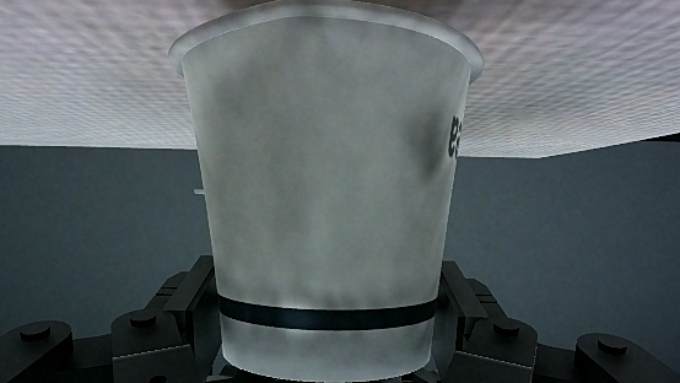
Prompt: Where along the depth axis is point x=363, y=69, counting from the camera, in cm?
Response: 10.3 cm

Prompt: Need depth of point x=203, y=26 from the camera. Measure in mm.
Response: 109 mm

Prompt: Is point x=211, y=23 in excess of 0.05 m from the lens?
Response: Yep

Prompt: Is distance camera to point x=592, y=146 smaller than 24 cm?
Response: Nope

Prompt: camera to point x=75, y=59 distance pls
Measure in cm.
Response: 21.7 cm

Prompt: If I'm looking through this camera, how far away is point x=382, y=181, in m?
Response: 0.110 m

